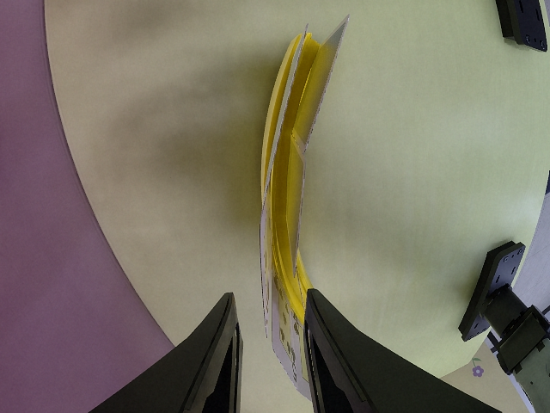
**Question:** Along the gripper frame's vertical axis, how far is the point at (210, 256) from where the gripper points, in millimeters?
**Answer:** It's 65 mm down in the gripper's frame.

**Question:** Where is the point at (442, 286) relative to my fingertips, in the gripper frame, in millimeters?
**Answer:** Move the gripper 238 mm right, 141 mm down and 127 mm forward.

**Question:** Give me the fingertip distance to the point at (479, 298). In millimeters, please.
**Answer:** Around 387 mm, I'd say.

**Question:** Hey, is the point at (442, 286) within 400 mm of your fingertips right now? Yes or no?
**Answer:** Yes.

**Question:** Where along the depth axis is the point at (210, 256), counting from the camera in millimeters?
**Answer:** Close to 231 mm.

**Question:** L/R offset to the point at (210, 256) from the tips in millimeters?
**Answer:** Just about 53 mm left.

